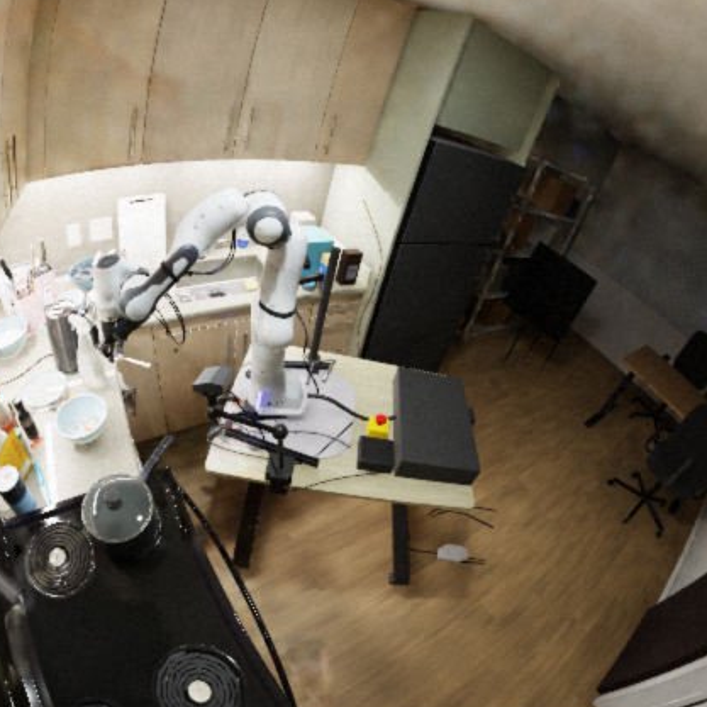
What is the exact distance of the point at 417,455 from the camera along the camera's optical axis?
1.265 m

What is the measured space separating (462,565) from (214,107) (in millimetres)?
2496

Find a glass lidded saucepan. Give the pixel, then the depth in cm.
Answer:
[124,511], 78.4 cm

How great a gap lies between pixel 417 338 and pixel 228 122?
168.0cm

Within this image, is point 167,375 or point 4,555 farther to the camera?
point 167,375

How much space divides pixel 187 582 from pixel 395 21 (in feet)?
7.602

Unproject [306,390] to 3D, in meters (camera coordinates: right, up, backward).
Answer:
(-0.174, -0.134, -1.469)

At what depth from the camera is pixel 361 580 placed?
1.730 meters

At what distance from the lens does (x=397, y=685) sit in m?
1.323

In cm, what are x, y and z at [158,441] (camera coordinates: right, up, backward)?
(-114.0, -47.4, -212.2)

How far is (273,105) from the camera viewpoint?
157.1 cm

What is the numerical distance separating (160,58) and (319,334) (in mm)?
1336

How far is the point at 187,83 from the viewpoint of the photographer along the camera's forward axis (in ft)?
4.299

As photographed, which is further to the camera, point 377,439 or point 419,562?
point 419,562

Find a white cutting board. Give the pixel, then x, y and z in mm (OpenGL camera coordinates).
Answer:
(138, 229), at (-1113, 649, -1827)

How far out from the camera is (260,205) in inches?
36.96

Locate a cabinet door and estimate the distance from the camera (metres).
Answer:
[192,29], 1.159 metres

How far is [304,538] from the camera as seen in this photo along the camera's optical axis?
1.861 m

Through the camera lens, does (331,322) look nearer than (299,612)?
No

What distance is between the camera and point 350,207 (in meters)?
2.206
